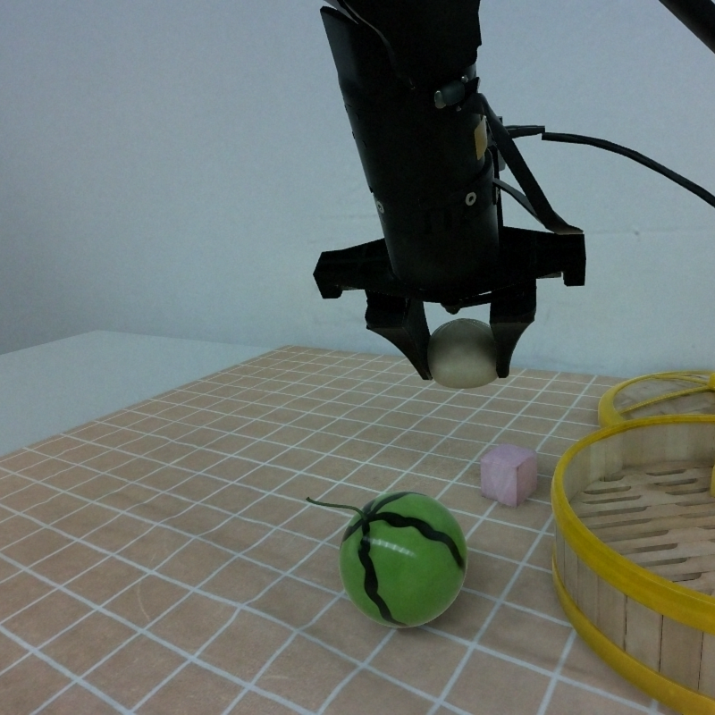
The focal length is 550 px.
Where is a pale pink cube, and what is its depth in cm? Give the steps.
Location: (510, 461)
Edges: (508, 443), (508, 504)
Apparent size = 504 - 443 = 61 px
Physical size ≈ 5.3 cm
Depth = focal length * physical size / apparent size = 550 * 5.3 / 61 = 47.8 cm
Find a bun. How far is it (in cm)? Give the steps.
Location: (466, 343)
Edges: (459, 318), (463, 388)
Apparent size = sqrt((463 - 459)^2 + (388 - 318)^2) = 70 px
Physical size ≈ 4.5 cm
Depth = focal length * physical size / apparent size = 550 * 4.5 / 70 = 35.4 cm
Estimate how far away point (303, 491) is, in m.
0.493
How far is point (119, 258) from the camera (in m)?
1.174
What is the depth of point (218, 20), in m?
0.860
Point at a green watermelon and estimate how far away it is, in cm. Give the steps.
Location: (401, 578)
Edges: (376, 497), (429, 620)
Apparent size = sqrt((429 - 376)^2 + (620 - 497)^2) = 134 px
Physical size ≈ 7.4 cm
Depth = focal length * physical size / apparent size = 550 * 7.4 / 134 = 30.4 cm
